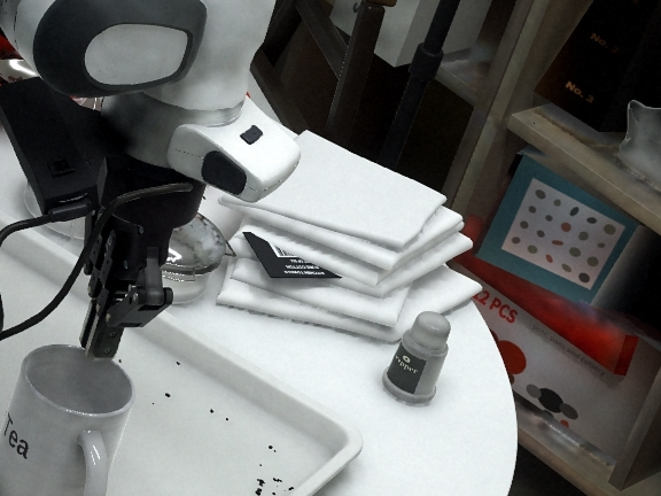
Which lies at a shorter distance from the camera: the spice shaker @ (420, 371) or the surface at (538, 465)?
the spice shaker @ (420, 371)
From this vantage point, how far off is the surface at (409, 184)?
2.30 metres
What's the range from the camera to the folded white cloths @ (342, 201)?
2.24 metres
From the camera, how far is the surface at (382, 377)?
2.17 metres
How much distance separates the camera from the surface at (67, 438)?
1.83 metres
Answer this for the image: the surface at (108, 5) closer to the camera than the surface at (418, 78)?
yes
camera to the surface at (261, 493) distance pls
1.98 metres
